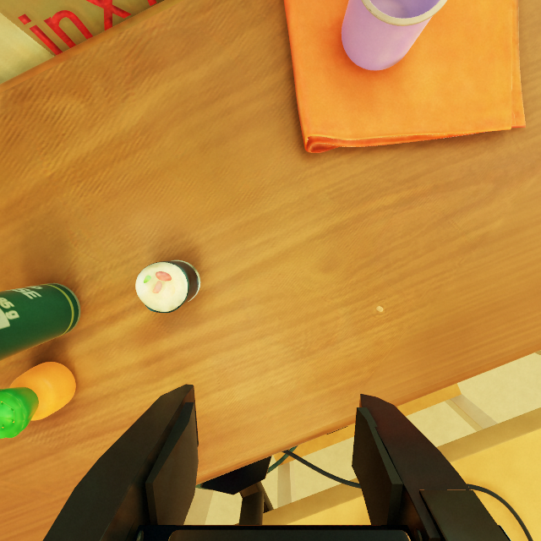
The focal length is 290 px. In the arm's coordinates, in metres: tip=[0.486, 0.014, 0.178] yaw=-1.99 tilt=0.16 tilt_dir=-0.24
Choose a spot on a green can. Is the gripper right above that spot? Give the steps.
Green can: pixel (19, 312)
Where the gripper would land: (277, 328)
Offset right in the image ≈ -0.149 m
Offset up in the image ≈ 0.022 m
Image right, in the arm's axes = (cos(yaw), sin(yaw)) = (cos(-1.99), sin(-1.99)) = (-0.407, -0.913)
Image up, in the arm's axes = (-sin(yaw), cos(yaw)) = (0.913, -0.407)
Move = offset right × image right + offset up × image up = -0.149 × (-0.407, -0.913) + 0.022 × (0.913, -0.407) = (0.081, 0.127) m
Goal = tip + move = (0.486, 0.014) + (0.081, 0.127) = (0.567, 0.141) m
Distance to move = √(0.081² + 0.127²) = 0.151 m
Lined up (within 0.02 m)? 0.151 ≥ 0.02, so no
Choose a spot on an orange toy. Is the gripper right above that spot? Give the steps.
Orange toy: pixel (54, 390)
Where the gripper would land: (277, 328)
Offset right in the image ≈ -0.154 m
Offset up in the image ≈ -0.039 m
Image right, in the arm's axes = (cos(yaw), sin(yaw)) = (cos(-1.99), sin(-1.99)) = (-0.407, -0.913)
Image up, in the arm's axes = (-sin(yaw), cos(yaw)) = (0.913, -0.407)
Move = offset right × image right + offset up × image up = -0.154 × (-0.407, -0.913) + (-0.039) × (0.913, -0.407) = (0.027, 0.156) m
Goal = tip + move = (0.486, 0.014) + (0.027, 0.156) = (0.513, 0.170) m
Distance to move = √(0.027² + 0.156²) = 0.158 m
Lined up (within 0.02 m)? 0.158 ≥ 0.02, so no
